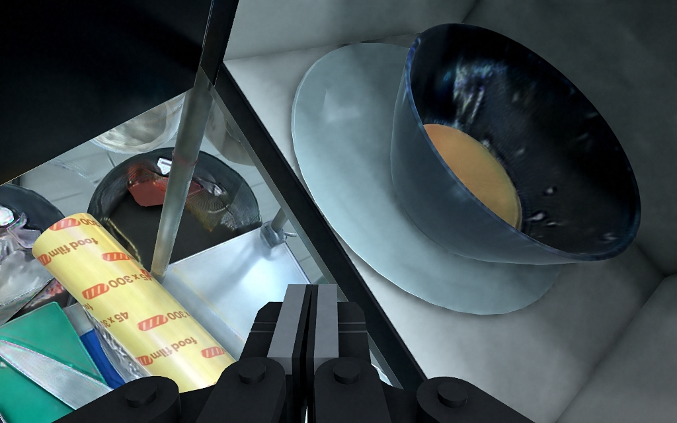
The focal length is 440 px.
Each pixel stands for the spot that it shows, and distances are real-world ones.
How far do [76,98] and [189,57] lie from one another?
0.078 m

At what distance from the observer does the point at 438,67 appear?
0.300 meters

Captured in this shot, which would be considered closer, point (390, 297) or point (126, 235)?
point (390, 297)

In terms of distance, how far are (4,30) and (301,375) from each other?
0.574 ft

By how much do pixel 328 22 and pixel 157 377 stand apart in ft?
0.998

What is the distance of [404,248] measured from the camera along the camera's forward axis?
282 mm

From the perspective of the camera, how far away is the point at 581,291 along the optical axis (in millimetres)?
338

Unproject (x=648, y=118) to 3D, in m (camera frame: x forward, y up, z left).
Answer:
(0.362, 0.076, -0.253)

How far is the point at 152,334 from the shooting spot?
0.659 m

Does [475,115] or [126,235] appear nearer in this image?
[475,115]

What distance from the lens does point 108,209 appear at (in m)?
1.258

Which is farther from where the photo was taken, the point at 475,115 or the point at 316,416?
the point at 475,115

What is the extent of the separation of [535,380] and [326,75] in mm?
251

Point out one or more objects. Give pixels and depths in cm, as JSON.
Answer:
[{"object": "chef knife", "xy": [45, 369], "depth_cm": 64.8}, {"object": "bowl", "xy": [459, 154], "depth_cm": 32.6}, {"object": "green cutting board", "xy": [49, 340], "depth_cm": 66.9}, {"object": "plastic wrap roll", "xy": [169, 344], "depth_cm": 66.0}]

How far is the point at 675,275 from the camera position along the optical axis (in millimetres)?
381

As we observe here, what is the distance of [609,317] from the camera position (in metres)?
0.336

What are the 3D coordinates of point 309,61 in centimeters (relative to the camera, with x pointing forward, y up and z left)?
(33.9, 11.4, 2.2)

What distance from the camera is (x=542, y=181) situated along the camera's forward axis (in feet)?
1.062
